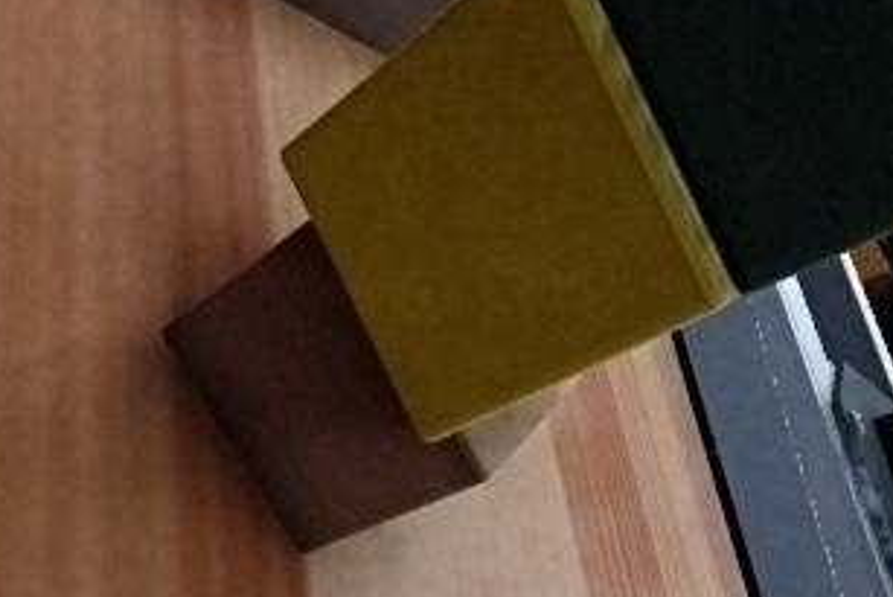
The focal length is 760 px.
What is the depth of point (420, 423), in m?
0.06
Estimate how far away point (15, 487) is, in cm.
6.5
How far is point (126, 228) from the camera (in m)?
0.08
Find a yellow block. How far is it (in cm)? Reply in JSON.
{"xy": [525, 254], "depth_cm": 5.6}
